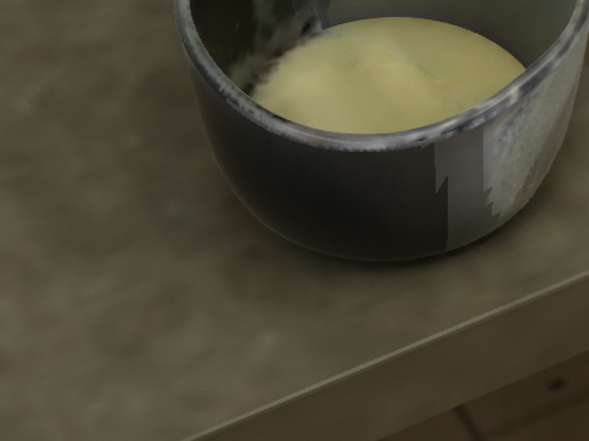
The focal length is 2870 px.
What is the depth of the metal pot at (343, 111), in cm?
150.2
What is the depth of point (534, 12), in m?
1.608
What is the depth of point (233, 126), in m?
1.482
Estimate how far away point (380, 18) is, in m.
1.658
